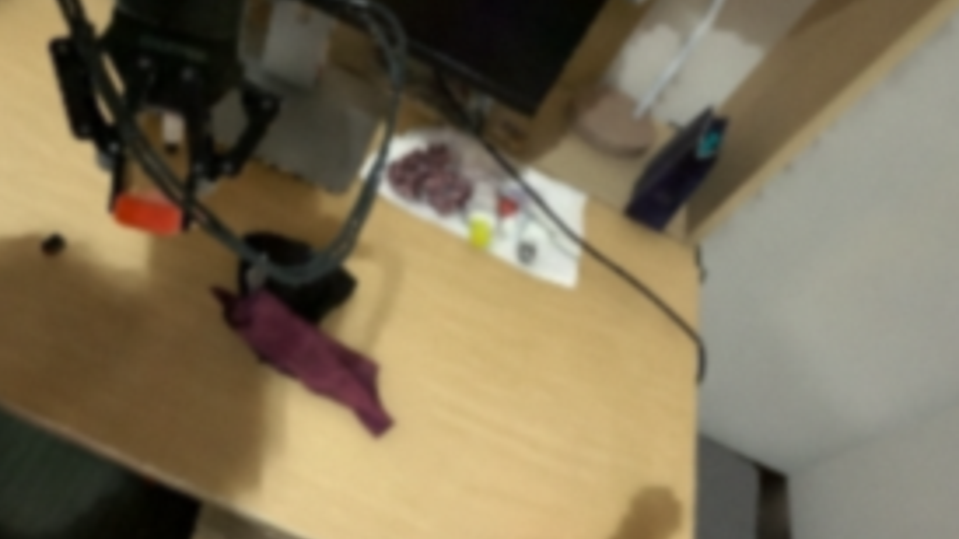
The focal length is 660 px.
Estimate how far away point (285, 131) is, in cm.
75.1
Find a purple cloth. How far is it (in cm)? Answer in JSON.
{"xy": [260, 309], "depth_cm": 52.0}
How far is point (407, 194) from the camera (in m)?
0.74
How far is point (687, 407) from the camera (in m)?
0.72
